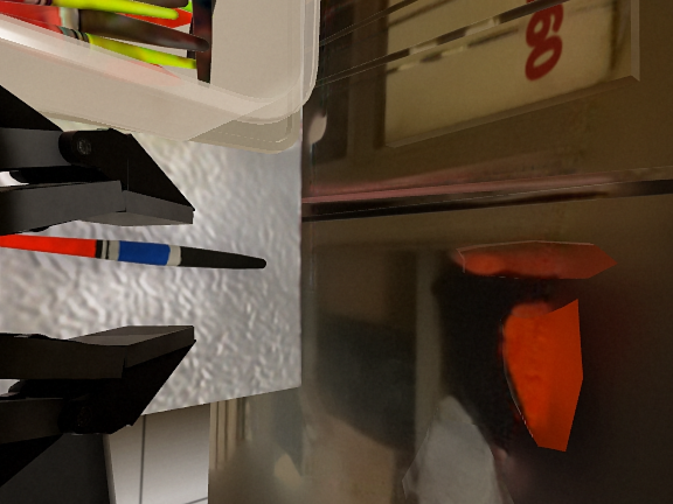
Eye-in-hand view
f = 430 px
The additional distance from the camera to the spot at (99, 497), beyond the orange slab at (536, 350), is 0.296 metres.
The additional distance from the camera to the spot at (442, 442), beyond the spot at (2, 100), is 0.306 metres.
The additional distance from the camera to the spot at (97, 448), beyond the spot at (409, 475), is 0.196 metres.
